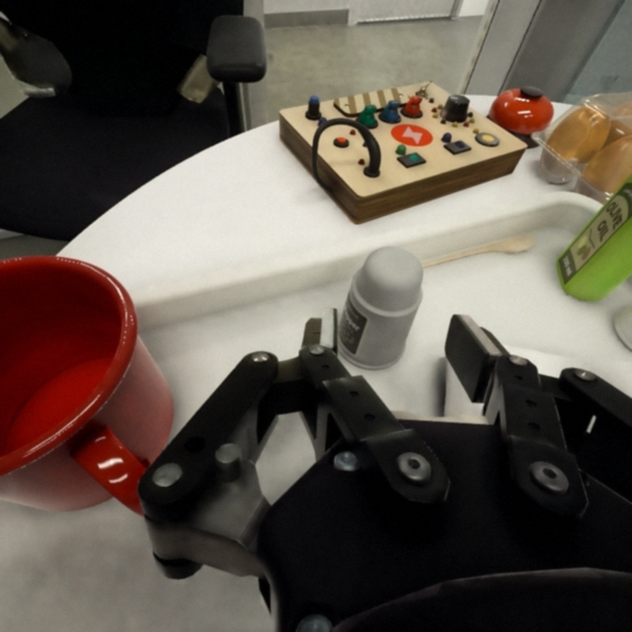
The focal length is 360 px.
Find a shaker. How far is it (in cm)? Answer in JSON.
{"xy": [393, 285], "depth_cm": 16.8}
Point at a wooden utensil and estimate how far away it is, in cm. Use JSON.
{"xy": [522, 244], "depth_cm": 28.9}
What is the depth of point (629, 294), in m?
0.269
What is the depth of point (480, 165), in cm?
32.6
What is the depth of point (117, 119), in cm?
87.6
